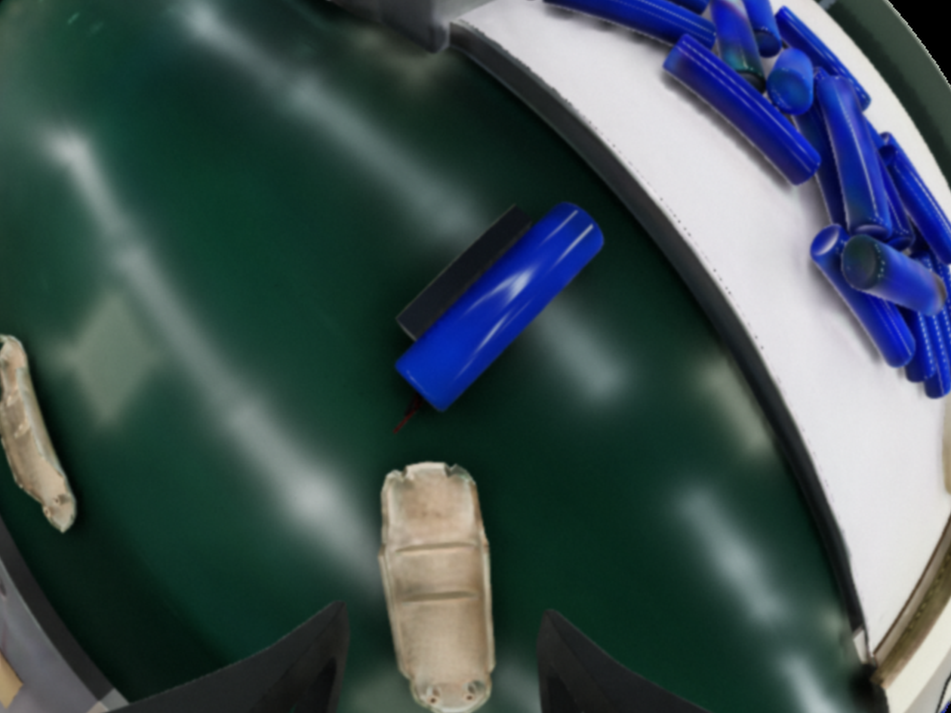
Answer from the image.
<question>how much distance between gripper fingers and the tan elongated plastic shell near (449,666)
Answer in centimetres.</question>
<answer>3.7 cm</answer>
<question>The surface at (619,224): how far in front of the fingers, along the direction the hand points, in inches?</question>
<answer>2.0 in</answer>
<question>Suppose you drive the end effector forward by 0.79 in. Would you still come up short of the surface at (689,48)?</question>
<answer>Yes</answer>
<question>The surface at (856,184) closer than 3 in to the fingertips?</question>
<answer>No</answer>
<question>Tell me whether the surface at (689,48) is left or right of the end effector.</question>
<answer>Right</answer>
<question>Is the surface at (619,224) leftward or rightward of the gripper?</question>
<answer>Right</answer>
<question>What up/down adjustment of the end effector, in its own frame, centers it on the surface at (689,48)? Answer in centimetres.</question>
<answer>17.5 cm up</answer>
